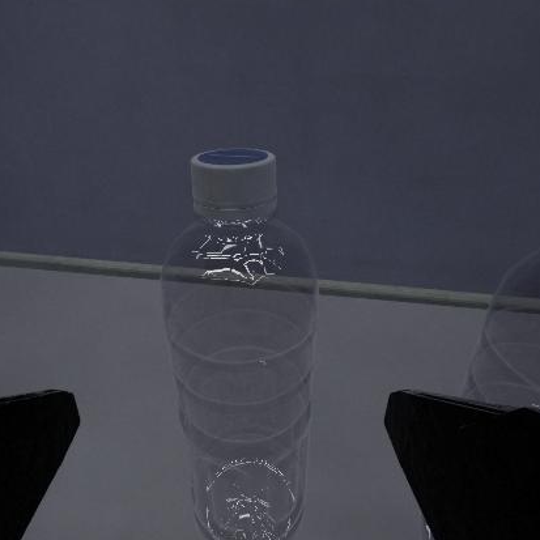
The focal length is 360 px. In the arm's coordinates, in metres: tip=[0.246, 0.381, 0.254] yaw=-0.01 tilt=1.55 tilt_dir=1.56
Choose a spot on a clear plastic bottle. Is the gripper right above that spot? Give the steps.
Clear plastic bottle: at (253, 443)
Going straight down, the gripper lands: below the image
Offset right in the image ≈ 0.006 m
Offset up in the image ≈ 0.024 m
Image right, in the arm's axes = (cos(yaw), sin(yaw)) = (cos(-0.01), sin(-0.01)) = (1.000, -0.010)
Image up, in the arm's axes = (-sin(yaw), cos(yaw)) = (0.010, 1.000)
Move = offset right × image right + offset up × image up = 0.006 × (1.000, -0.010) + 0.024 × (0.010, 1.000) = (0.006, 0.024) m
Goal = tip + move = (0.246, 0.381) + (0.006, 0.024) = (0.252, 0.405) m
Distance to move = √(0.006² + 0.024²) = 0.025 m
Lined up (within 0.02 m)? 0.025 ≥ 0.02, so no
